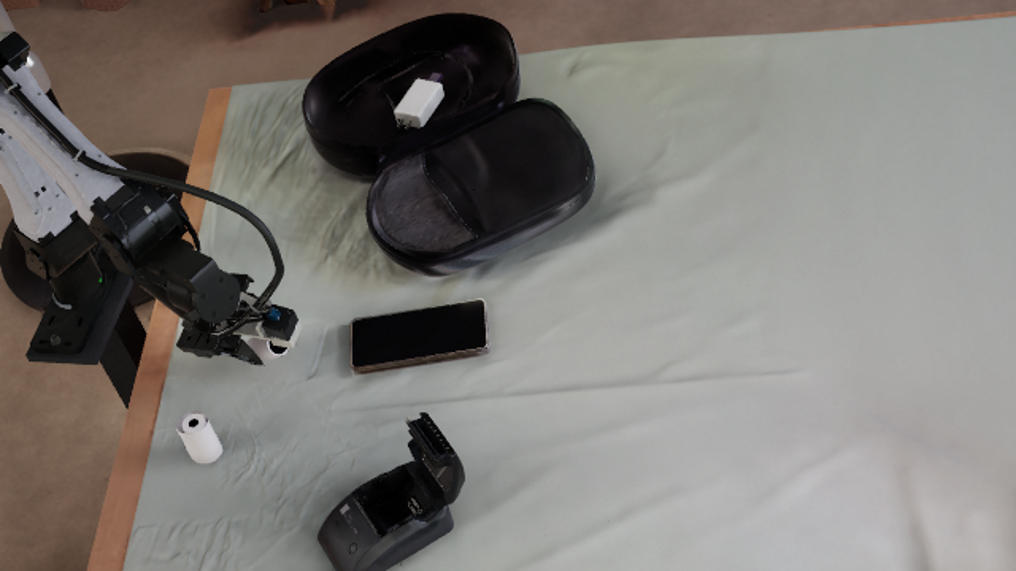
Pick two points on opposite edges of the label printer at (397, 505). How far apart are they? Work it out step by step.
Physical span: about 9.9 cm
Opposite edges: (368, 481), (439, 539)
Span in pixels = sqrt((439 - 368)^2 + (539 - 481)^2) = 92 px
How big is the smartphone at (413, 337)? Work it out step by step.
Physical span: about 16.8 cm
Opposite edges: (349, 348), (488, 326)
Span in pixels = sqrt((488 - 349)^2 + (348 - 326)^2) = 141 px
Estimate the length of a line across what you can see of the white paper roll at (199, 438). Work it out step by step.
Physical span: about 6.4 cm
Opposite edges: (187, 414), (211, 461)
Span in pixels = sqrt((211 - 187)^2 + (461 - 414)^2) = 53 px
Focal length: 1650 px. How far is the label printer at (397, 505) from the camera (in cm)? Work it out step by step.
Depth = focal length * physical span / span in pixels = 1650 * 9.9 / 92 = 177.6 cm
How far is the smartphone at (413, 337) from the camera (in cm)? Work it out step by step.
Depth = focal length * physical span / span in pixels = 1650 * 16.8 / 141 = 196.6 cm
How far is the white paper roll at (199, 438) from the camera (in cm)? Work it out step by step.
Depth = focal length * physical span / span in pixels = 1650 * 6.4 / 53 = 199.2 cm
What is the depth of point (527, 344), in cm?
193.3
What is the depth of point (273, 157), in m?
2.224
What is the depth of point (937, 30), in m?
2.174
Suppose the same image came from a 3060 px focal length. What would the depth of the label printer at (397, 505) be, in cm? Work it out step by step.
Depth = focal length * physical span / span in pixels = 3060 * 9.9 / 92 = 329.3 cm
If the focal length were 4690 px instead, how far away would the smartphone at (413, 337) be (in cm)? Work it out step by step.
Depth = focal length * physical span / span in pixels = 4690 * 16.8 / 141 = 558.8 cm
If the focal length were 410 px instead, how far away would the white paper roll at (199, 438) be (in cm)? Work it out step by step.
Depth = focal length * physical span / span in pixels = 410 * 6.4 / 53 = 49.5 cm
